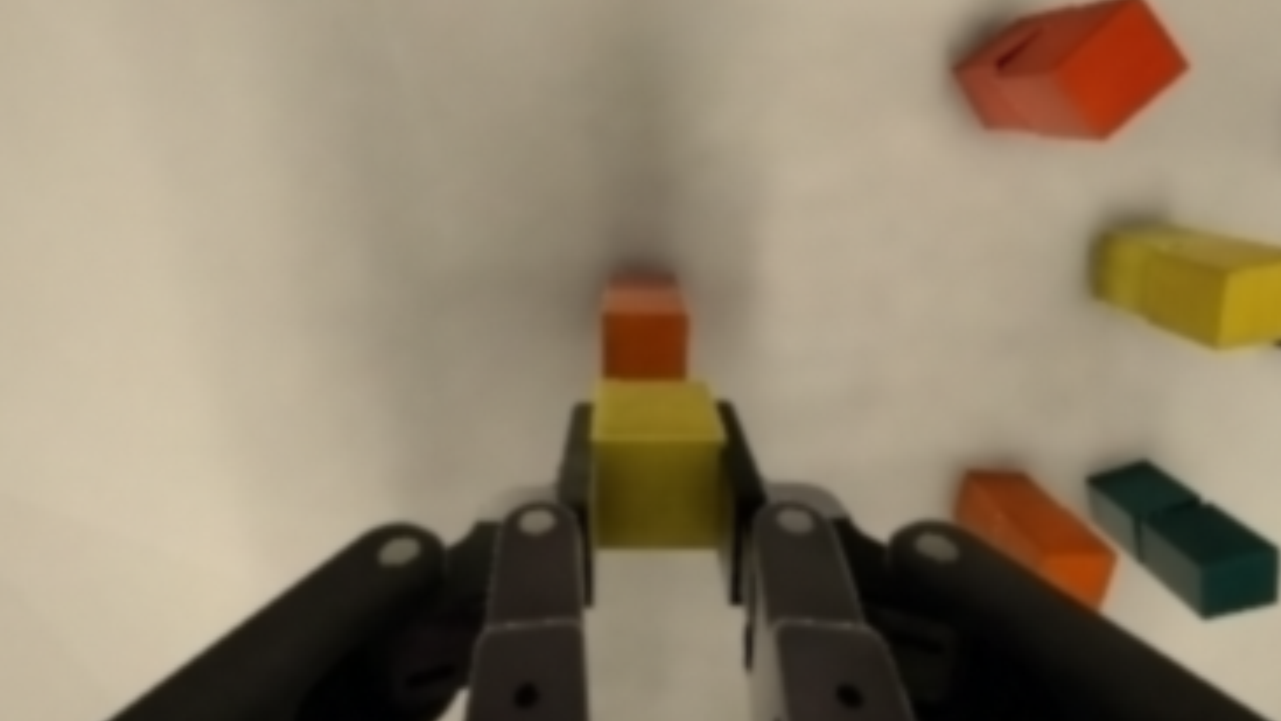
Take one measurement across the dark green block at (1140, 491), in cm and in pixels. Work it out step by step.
Real size ≈ 3.4 cm
Edge pixels: (1103, 531), (1161, 469)
Apparent size = √((1161 − 1103)² + (531 − 469)²) = 85 px
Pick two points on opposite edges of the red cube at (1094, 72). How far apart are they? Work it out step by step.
Real size ≈ 3.5 cm
Edge pixels: (1051, 21), (1133, 117)
Apparent size = √((1133 − 1051)² + (117 − 21)²) = 126 px
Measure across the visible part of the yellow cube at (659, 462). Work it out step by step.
Real size ≈ 3.4 cm
Edge pixels: (659, 382), (659, 549)
Apparent size = 549 − 382 = 167 px
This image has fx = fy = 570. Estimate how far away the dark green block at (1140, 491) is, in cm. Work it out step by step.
Distance = focal length × real size / apparent size = 570 × 3.4 / 85 = 22.8 cm
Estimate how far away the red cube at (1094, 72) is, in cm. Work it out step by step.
Distance = focal length × real size / apparent size = 570 × 3.5 / 126 = 15.8 cm
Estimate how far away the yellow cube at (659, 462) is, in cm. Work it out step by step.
Distance = focal length × real size / apparent size = 570 × 3.4 / 167 = 11.6 cm
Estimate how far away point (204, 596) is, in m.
0.268
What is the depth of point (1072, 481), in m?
0.246
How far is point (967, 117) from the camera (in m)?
0.199
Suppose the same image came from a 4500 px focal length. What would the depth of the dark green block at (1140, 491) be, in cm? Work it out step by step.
Distance = focal length × real size / apparent size = 4500 × 3.4 / 85 = 180.0 cm
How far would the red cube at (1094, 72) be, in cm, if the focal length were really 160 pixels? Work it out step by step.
Distance = focal length × real size / apparent size = 160 × 3.5 / 126 = 4.4 cm
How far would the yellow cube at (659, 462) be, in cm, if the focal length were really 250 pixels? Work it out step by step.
Distance = focal length × real size / apparent size = 250 × 3.4 / 167 = 5.1 cm
